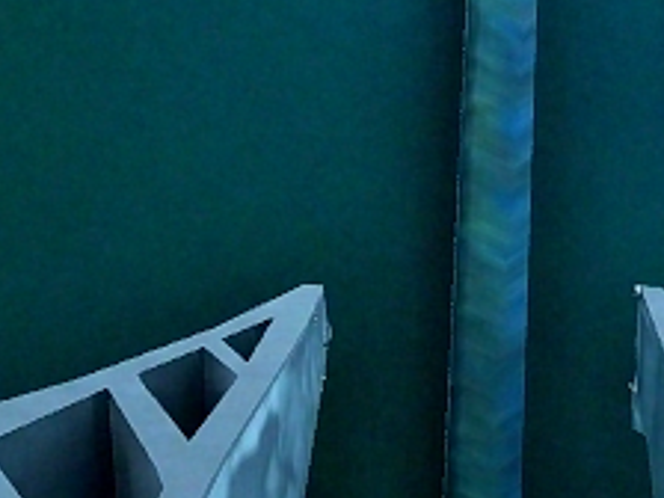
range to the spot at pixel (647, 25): 13.6 cm
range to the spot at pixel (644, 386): 11.3 cm
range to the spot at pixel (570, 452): 12.7 cm
